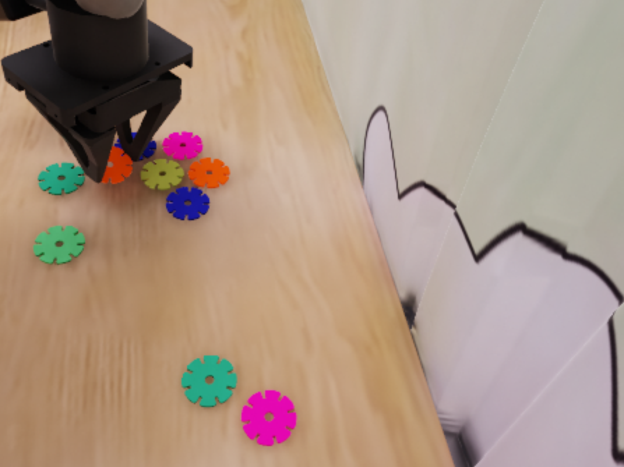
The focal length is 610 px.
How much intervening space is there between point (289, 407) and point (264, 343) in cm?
4.6

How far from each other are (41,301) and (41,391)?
0.061 meters

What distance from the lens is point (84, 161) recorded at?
437 millimetres

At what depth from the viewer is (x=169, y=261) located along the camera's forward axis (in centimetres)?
43.8

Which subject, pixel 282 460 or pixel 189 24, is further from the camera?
pixel 189 24

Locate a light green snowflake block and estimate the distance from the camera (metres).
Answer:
(69,248), 0.429 metres

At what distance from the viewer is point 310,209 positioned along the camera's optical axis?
488 millimetres

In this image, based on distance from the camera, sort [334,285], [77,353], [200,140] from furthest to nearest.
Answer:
[200,140] → [334,285] → [77,353]

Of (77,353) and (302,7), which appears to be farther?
(302,7)

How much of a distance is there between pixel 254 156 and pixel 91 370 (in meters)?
0.216

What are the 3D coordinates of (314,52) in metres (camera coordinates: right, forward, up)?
(0.002, 0.625, 0.191)

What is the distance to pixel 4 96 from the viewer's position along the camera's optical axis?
20.29 inches

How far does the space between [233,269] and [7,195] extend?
0.576ft

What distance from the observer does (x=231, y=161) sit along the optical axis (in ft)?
1.667

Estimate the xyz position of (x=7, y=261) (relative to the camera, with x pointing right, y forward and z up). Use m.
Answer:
(-0.204, 0.419, -0.017)

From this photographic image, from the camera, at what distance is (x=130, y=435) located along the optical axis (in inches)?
14.25

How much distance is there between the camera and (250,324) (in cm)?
41.7

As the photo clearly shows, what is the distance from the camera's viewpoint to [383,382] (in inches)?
15.93

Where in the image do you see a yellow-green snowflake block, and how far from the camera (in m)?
(175, 181), 0.481 m

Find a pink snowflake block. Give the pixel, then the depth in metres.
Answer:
(263, 431), 0.371 metres
